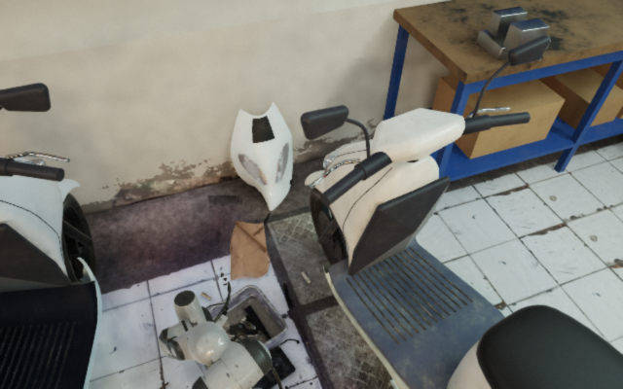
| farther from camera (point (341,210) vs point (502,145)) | Point (502,145). |
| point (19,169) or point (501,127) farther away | Point (501,127). |
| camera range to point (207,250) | 2.2 meters. |
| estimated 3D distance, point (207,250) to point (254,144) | 0.6 meters. |
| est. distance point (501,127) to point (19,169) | 2.1 meters. |
